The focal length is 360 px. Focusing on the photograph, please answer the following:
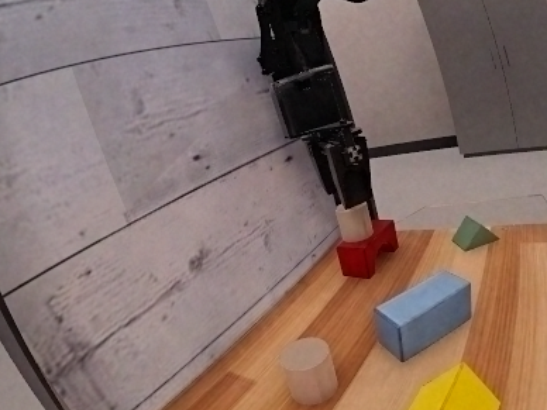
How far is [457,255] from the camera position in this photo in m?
0.289

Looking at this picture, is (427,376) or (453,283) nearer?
(427,376)

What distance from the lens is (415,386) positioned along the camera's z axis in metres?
0.174

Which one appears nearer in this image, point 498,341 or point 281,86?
point 498,341

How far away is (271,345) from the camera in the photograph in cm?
25.3

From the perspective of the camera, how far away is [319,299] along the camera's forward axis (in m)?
0.297

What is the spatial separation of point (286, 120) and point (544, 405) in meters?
0.255

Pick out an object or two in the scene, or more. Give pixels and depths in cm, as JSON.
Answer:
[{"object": "beige cylinder", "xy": [303, 372], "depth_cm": 17.8}, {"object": "red arch block", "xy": [348, 254], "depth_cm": 30.7}, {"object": "blue block", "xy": [446, 302], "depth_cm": 19.7}, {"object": "yellow roof block", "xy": [446, 409], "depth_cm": 10.5}, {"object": "green roof block", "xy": [468, 240], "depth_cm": 29.1}]

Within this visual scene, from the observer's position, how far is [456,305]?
0.658ft

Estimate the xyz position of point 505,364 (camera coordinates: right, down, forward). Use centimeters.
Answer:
(13.3, 8.4, 16.2)

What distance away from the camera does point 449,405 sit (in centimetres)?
10.6

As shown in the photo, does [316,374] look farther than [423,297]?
No

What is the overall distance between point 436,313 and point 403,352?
3.0 centimetres

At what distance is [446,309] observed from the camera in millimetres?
198

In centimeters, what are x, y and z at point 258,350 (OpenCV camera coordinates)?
(-0.9, 10.6, 25.2)

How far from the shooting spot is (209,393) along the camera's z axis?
8.55 inches

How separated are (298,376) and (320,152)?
8.20 inches

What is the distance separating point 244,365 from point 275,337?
3.5 cm
